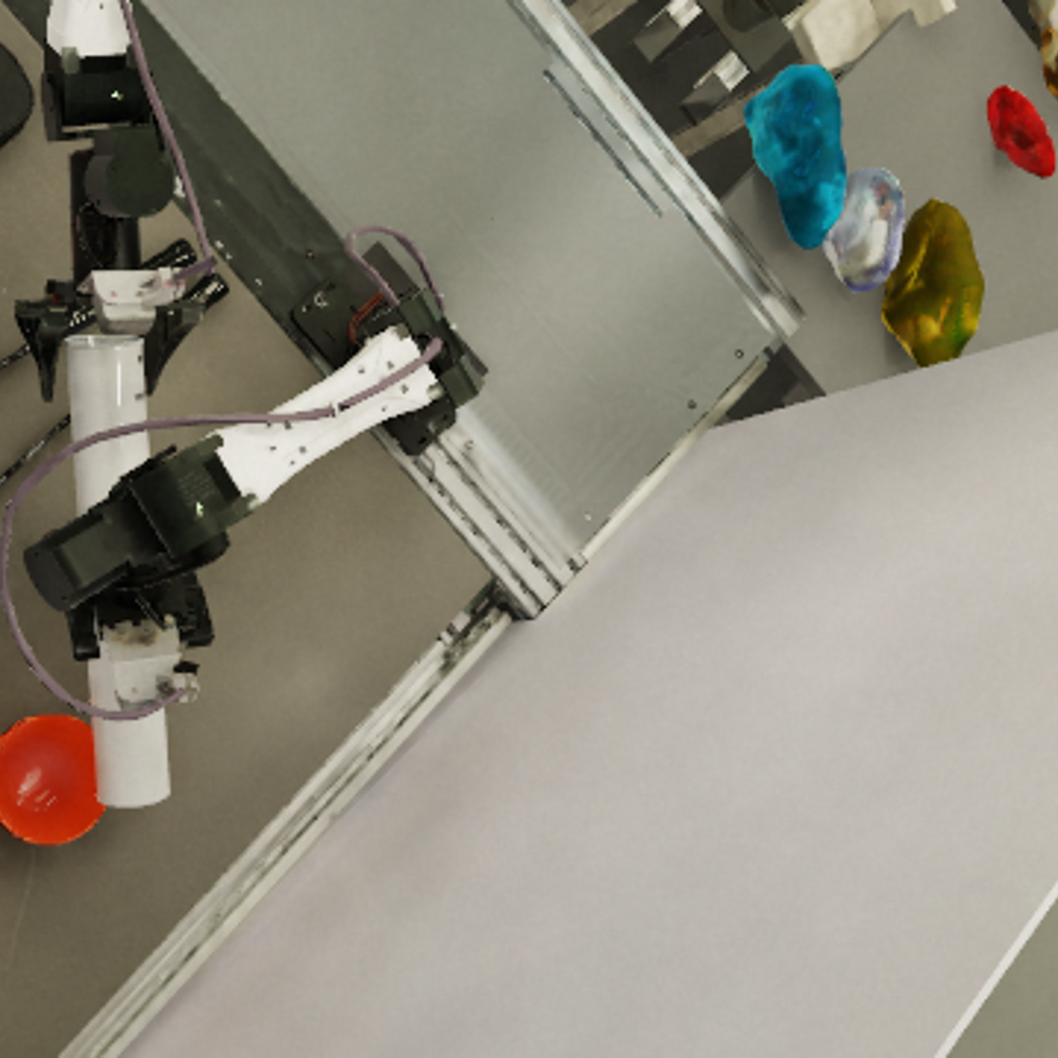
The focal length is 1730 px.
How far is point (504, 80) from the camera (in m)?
1.891
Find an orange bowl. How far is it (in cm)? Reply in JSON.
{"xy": [27, 780], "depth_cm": 159.3}
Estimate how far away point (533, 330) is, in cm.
187.0
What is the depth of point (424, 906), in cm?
142.9
